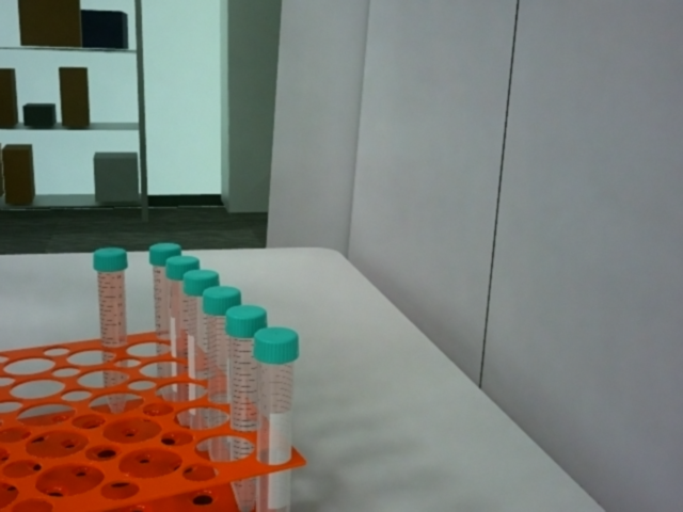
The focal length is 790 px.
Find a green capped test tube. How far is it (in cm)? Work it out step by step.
Location: (270, 377)
Edge pixels: (257, 412), (292, 412)
Size in the image = 292 - 257 = 35 px
True size: about 1.6 cm
Depth = focal length * true size / size in the image = 790 * 1.6 / 35 = 36.1 cm
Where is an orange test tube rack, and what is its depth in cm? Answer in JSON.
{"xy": [144, 494], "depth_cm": 34.4}
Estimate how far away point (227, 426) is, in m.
0.410
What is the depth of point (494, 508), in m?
0.446
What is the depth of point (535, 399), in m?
0.573
